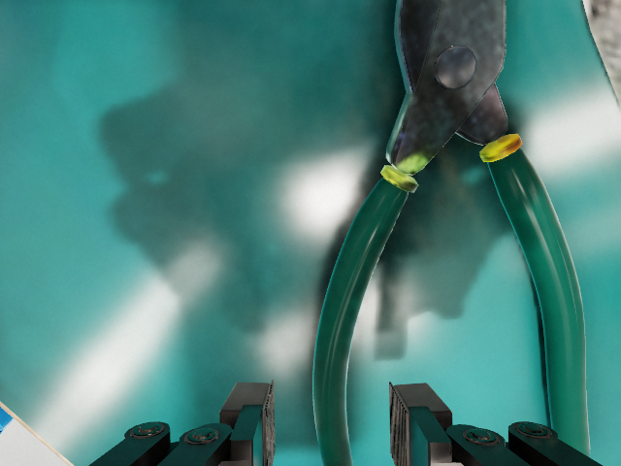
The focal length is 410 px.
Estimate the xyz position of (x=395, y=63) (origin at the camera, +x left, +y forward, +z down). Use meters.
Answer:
(-0.018, 0.090, -0.037)

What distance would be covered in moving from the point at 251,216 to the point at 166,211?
21 mm

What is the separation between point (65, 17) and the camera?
8.7cm

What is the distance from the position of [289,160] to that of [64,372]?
91 mm

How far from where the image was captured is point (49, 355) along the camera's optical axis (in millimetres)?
118

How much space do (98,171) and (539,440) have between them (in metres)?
0.105

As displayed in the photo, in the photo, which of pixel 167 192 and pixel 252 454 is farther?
pixel 167 192

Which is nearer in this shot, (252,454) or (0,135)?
(252,454)

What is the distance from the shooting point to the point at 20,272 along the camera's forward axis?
0.355 feet

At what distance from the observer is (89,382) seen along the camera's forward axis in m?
0.122

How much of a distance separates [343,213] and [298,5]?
47mm

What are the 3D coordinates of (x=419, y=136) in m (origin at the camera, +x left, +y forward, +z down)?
(-0.023, 0.087, -0.020)

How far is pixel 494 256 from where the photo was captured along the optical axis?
0.107 m

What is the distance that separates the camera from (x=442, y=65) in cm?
8.0

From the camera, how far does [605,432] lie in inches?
5.06

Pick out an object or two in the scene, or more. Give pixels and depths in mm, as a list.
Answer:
- cutting pliers (445, 92): 84 mm

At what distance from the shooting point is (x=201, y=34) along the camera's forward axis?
88 millimetres
